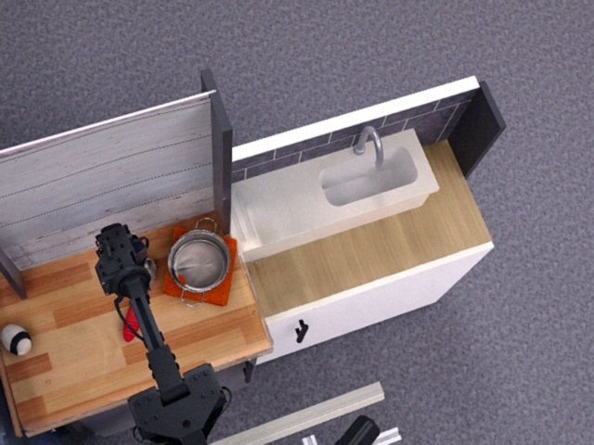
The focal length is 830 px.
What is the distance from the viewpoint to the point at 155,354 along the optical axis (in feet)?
3.17

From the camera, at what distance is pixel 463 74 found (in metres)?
2.21

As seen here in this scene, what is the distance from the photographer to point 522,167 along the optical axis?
84.23 inches

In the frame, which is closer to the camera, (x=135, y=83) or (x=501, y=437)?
(x=501, y=437)

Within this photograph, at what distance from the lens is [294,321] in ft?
5.03

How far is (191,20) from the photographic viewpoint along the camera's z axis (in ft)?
7.20

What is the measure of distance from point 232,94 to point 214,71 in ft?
0.26

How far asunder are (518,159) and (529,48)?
334mm

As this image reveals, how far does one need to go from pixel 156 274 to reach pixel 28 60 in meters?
1.02

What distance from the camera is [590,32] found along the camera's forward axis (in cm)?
228.7

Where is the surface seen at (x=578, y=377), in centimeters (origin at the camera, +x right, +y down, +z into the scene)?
(66.8, 36.8, 197.5)

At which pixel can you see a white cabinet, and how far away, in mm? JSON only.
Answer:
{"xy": [406, 293], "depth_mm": 1696}

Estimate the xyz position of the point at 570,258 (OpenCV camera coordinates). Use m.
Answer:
(0.679, 0.089, 2.071)

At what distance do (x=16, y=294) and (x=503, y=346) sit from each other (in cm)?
116.0

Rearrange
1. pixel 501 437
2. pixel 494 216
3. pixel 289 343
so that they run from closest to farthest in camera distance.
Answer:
pixel 289 343, pixel 501 437, pixel 494 216

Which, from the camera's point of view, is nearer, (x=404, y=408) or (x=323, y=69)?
(x=404, y=408)

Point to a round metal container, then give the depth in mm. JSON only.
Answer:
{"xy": [206, 270], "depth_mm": 1356}

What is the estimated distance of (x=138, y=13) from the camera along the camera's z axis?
218.8 centimetres

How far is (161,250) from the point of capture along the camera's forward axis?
4.492 ft
